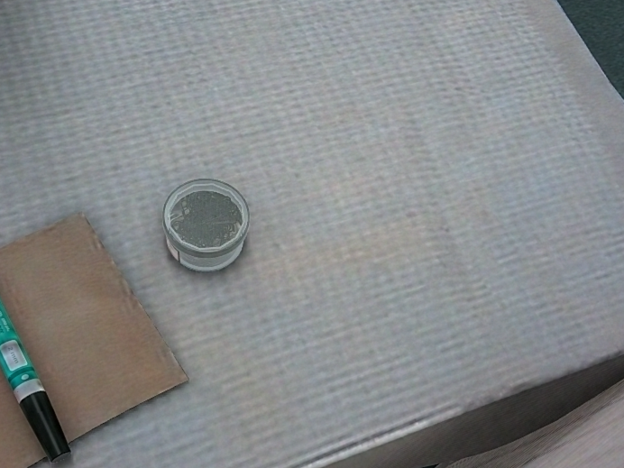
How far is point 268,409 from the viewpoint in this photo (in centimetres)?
50.2

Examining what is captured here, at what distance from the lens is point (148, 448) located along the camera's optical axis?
0.479 metres

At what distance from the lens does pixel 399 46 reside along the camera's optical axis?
0.676 meters

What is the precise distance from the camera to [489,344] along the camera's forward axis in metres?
0.548

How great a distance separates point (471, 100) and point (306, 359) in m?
0.283

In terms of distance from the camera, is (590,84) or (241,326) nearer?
(241,326)

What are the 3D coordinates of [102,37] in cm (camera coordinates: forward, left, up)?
(63.2, 17.4, 16.3)

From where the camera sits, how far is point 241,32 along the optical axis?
0.657 meters

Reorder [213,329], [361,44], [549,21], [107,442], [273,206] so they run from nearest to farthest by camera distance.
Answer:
1. [107,442]
2. [213,329]
3. [273,206]
4. [361,44]
5. [549,21]

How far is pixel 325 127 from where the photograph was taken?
2.037 ft

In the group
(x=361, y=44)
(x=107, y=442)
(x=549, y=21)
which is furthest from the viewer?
(x=549, y=21)

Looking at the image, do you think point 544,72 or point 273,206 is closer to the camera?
point 273,206

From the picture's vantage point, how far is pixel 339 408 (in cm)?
50.9

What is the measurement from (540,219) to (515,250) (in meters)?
0.039

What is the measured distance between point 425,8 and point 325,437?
0.412 meters

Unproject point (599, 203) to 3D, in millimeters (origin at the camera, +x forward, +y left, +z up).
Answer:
(624, -238, 25)

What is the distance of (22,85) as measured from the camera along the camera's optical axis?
0.597 metres

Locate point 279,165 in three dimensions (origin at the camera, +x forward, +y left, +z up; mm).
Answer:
(596, 26, 54)

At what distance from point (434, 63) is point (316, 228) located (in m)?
0.206

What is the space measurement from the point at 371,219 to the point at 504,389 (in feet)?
0.525

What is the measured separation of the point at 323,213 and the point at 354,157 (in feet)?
0.199

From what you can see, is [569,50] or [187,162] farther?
[569,50]

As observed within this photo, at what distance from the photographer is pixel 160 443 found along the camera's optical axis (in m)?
0.481
